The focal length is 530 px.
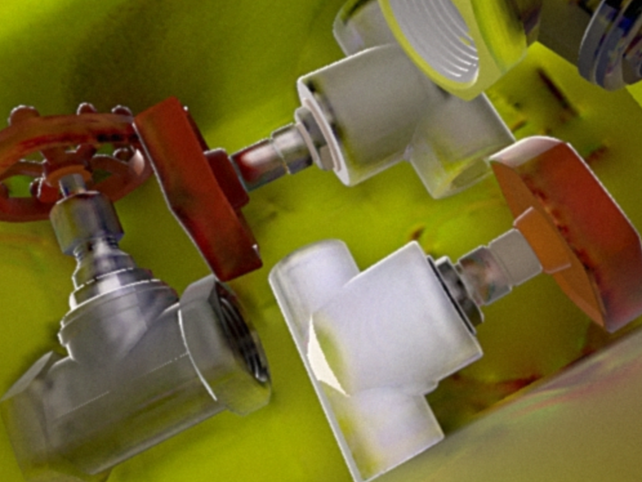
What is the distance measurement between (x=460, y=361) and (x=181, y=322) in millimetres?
76

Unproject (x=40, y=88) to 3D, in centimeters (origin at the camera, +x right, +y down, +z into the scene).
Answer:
(-8.8, -4.9, 17.7)

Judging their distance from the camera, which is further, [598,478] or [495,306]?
[495,306]

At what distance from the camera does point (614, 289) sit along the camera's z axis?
0.124 m

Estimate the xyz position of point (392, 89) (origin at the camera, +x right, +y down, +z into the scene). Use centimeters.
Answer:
(2.2, -4.6, 15.8)

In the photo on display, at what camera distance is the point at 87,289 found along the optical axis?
6.41 inches

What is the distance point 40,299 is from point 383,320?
11.3cm

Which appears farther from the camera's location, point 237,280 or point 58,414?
point 237,280

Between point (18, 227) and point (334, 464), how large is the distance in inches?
5.11

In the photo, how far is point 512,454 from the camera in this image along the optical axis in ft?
0.408

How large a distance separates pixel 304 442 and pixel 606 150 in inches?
5.59

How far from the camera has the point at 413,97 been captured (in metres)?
0.158

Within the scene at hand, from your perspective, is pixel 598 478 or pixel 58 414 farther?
pixel 58 414

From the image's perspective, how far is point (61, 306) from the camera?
0.188m

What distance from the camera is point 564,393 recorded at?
142 millimetres

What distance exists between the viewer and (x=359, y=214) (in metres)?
0.190

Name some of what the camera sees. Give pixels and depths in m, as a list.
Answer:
- grey plastic stop valve [362,103]: 0.157 m
- white stop valve [378,382]: 0.142 m

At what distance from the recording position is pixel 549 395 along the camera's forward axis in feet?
0.480
